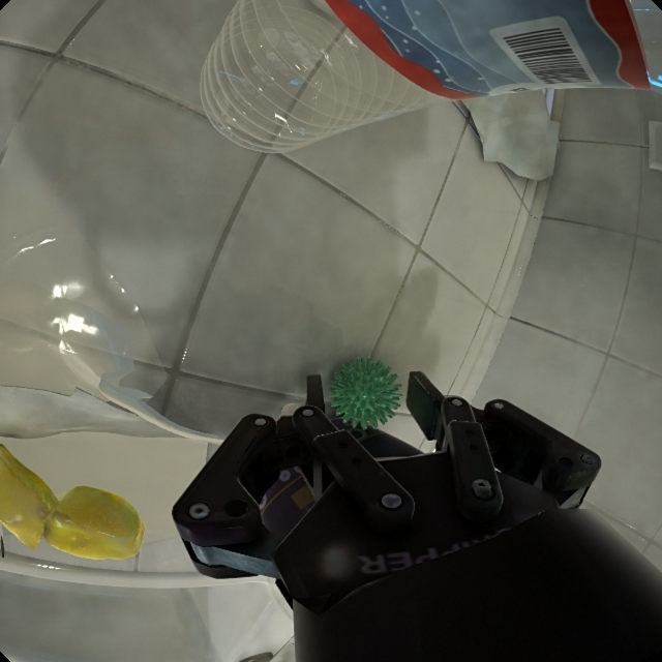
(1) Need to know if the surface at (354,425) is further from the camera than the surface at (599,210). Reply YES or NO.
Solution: NO.
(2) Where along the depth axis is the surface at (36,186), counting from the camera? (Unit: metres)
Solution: Around 0.077 m.
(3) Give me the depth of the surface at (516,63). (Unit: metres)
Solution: Around 0.029 m.
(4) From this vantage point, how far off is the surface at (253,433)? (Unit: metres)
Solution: Around 0.105 m.
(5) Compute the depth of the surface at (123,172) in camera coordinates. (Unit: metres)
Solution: Around 0.096 m.
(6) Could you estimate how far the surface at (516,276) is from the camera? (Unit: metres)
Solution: Around 0.268 m.
